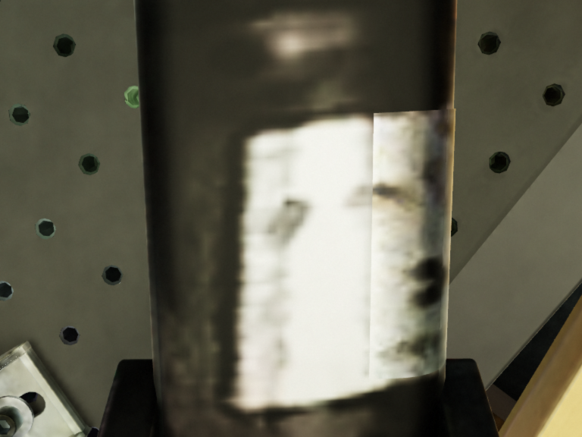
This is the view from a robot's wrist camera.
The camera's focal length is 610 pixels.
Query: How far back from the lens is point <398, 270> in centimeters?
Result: 8.4 centimetres
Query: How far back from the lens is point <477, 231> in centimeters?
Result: 19.3 centimetres
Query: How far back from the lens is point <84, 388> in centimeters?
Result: 20.4 centimetres
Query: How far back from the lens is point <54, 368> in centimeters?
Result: 20.3 centimetres
